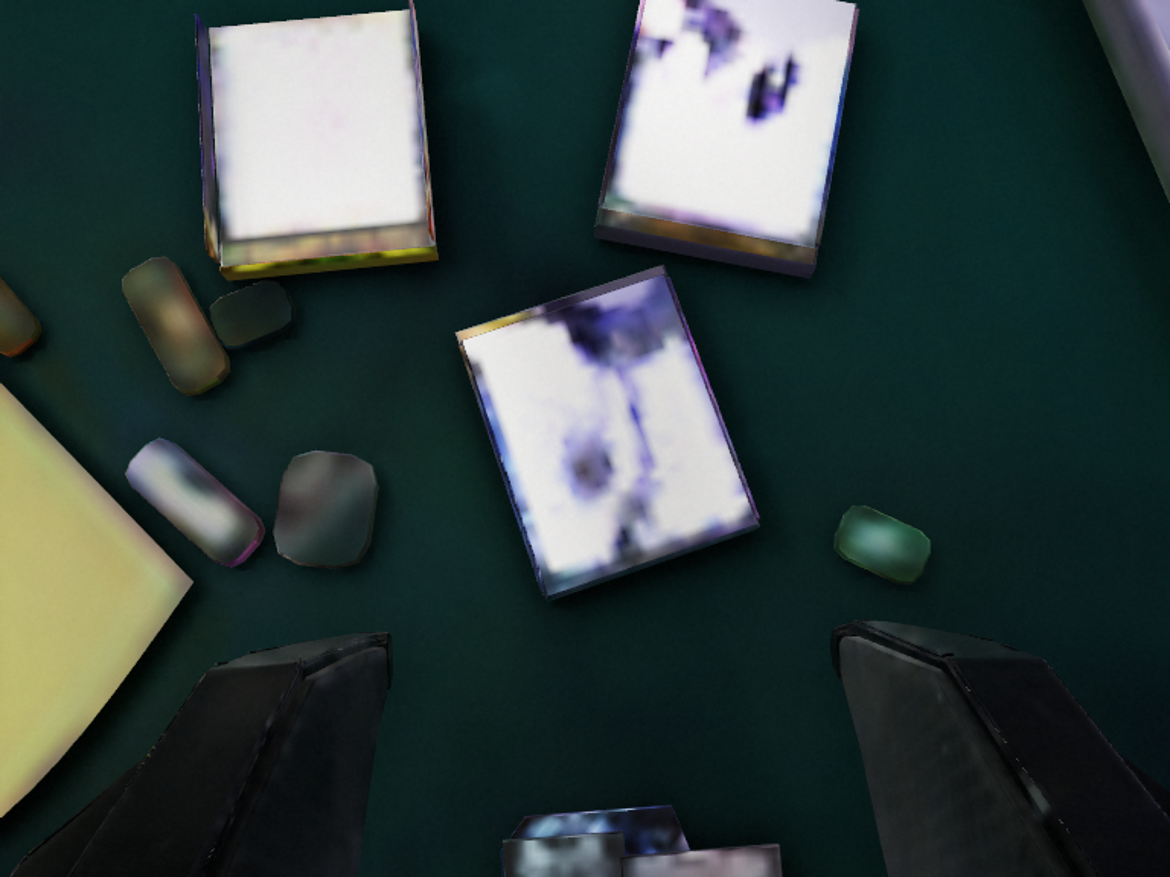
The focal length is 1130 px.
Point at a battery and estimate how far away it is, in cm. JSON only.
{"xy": [325, 101], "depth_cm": 14.1}
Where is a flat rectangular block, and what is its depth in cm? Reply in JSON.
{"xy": [584, 436], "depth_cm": 13.3}
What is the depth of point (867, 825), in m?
0.130
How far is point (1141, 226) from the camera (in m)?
0.144
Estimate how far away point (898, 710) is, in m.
0.086
